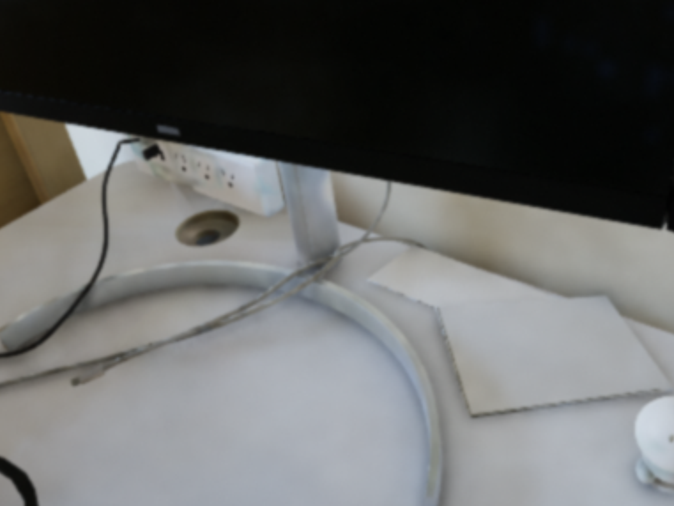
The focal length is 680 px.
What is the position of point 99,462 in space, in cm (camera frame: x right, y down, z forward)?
(-17.1, 15.1, 49.2)

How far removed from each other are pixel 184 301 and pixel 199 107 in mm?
253

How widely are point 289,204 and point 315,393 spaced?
172mm

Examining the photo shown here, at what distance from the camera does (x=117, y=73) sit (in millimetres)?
442

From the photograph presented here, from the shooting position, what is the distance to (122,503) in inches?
18.14

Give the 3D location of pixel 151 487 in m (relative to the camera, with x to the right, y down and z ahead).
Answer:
(-0.128, 0.161, 0.468)

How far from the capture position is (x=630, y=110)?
29.0 centimetres

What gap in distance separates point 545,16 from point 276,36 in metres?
0.14

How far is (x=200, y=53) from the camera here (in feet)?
1.30

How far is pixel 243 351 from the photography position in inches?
22.23

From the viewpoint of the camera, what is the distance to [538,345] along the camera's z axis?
51.6cm

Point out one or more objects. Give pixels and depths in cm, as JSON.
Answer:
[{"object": "short cable", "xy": [92, 375], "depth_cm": 55.6}, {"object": "notepad", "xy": [531, 356], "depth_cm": 50.8}, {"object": "envelope", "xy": [448, 283], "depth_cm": 59.3}]

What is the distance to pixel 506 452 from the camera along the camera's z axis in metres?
0.45

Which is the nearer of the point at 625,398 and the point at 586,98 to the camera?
the point at 586,98

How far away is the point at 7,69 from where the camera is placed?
0.50 m

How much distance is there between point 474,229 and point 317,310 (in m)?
0.16

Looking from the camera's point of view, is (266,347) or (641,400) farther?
(266,347)

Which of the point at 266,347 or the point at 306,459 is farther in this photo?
the point at 266,347
